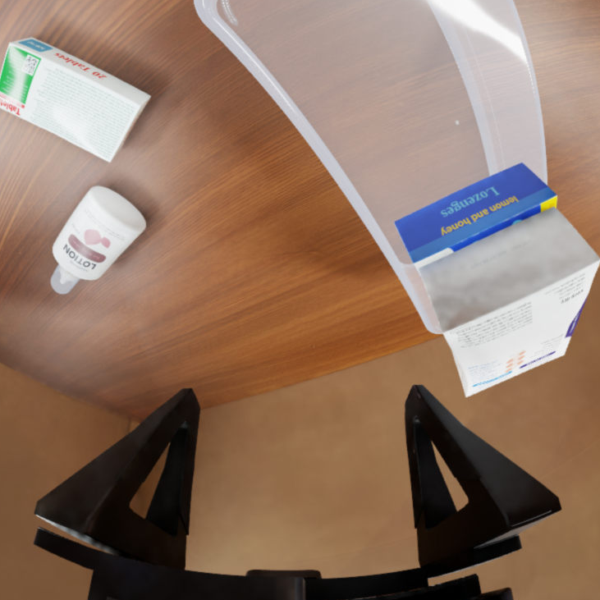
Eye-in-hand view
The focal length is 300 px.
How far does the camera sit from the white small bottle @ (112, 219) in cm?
Around 20.7 cm

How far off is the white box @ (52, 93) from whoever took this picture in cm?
Around 11.9 cm

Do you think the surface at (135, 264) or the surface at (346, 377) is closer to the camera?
The surface at (135, 264)

